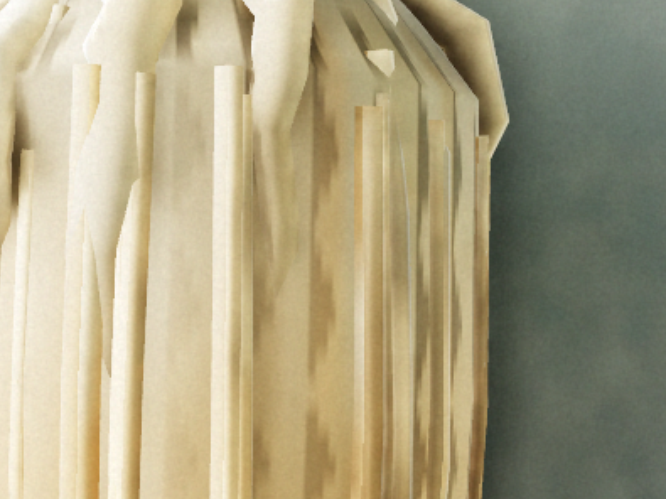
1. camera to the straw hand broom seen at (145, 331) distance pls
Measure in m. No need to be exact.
0.09 metres
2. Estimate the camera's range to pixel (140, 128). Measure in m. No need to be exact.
0.09 metres
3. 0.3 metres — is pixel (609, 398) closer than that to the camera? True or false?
true
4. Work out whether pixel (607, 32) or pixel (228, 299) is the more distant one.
pixel (607, 32)
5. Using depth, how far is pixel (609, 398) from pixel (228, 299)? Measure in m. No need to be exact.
0.05 metres
